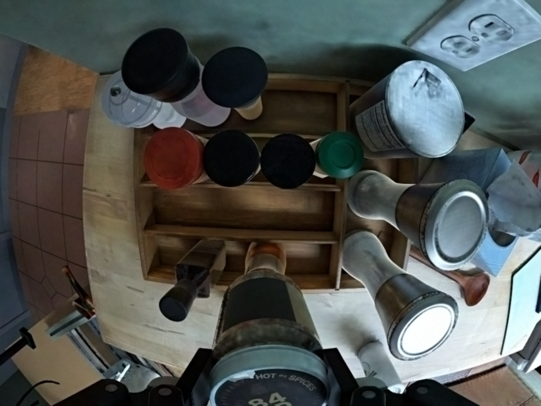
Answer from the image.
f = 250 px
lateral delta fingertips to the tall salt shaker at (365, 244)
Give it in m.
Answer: 0.118 meters to the right.
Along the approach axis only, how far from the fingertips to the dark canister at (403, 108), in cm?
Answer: Approx. 4.3 centimeters.
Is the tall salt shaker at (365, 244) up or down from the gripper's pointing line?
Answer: Up.
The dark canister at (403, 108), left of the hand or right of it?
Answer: Right.
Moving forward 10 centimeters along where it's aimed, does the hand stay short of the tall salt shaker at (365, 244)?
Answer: Yes.
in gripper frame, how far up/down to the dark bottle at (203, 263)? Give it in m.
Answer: 0.032 meters up.
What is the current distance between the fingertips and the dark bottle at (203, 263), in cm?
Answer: Approx. 16.2 centimeters.
